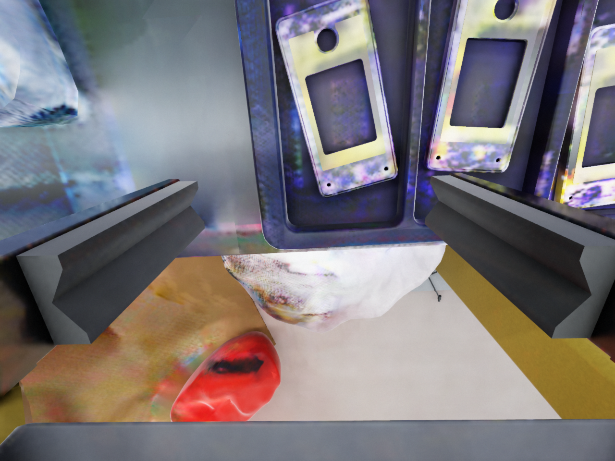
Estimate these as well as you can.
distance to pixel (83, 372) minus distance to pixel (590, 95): 1.167 metres
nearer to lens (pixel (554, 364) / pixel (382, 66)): pixel (382, 66)
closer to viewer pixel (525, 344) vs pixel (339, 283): pixel (339, 283)
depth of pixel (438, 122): 0.172 metres
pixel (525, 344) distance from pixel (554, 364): 0.067 metres
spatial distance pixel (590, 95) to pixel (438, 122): 0.086 metres
